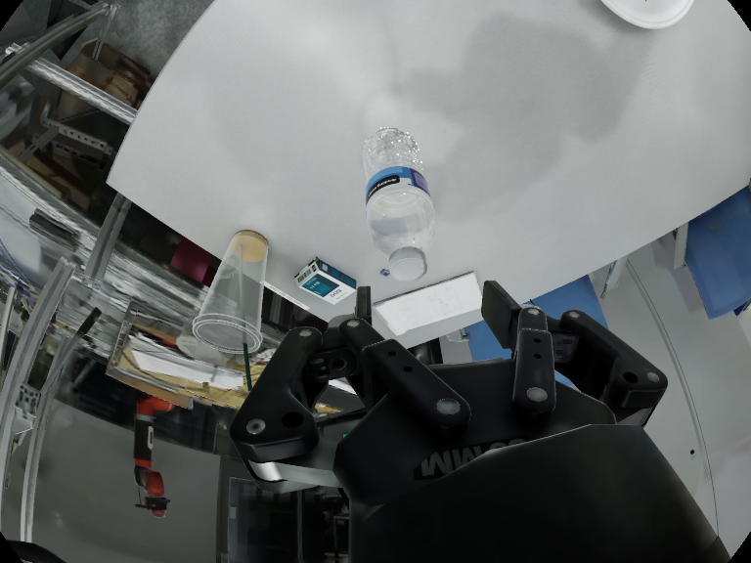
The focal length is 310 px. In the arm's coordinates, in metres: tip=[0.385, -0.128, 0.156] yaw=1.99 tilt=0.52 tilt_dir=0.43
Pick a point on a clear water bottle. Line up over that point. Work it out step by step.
Clear water bottle: pixel (396, 183)
Where the gripper would land: (390, 116)
Error right in the image ≈ -0.005 m
Error up in the image ≈ -0.010 m
Image right, in the arm's axes = (cos(yaw), sin(yaw)) = (cos(1.99), sin(1.99)) = (-0.407, 0.913)
Image up, in the arm's axes = (-sin(yaw), cos(yaw)) = (-0.913, -0.407)
Move = error right × image right + error up × image up = -0.005 × (-0.407, 0.913) + (-0.010) × (-0.913, -0.407) = (0.011, 0.000) m
New position = tip + move = (0.385, -0.128) + (0.011, 0.000) = (0.396, -0.128) m
Distance to move = √(0.011² + 0.000²) = 0.011 m
Already lined up (within 0.02 m)? 0.011 < 0.02, so yes
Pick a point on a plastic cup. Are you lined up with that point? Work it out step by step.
Plastic cup: pixel (247, 281)
Where the gripper would land: (390, 116)
Error right in the image ≈ -0.197 m
Error up in the image ≈ -0.165 m
Image right, in the arm's axes = (cos(yaw), sin(yaw)) = (cos(1.99), sin(1.99)) = (-0.407, 0.913)
Image up, in the arm's axes = (-sin(yaw), cos(yaw)) = (-0.913, -0.407)
Move = error right × image right + error up × image up = -0.197 × (-0.407, 0.913) + (-0.165) × (-0.913, -0.407) = (0.231, -0.113) m
New position = tip + move = (0.385, -0.128) + (0.231, -0.113) = (0.616, -0.241) m
Distance to move = √(0.231² + (-0.113)²) = 0.257 m
Lined up (within 0.02 m)? 0.257 ≥ 0.02, so no
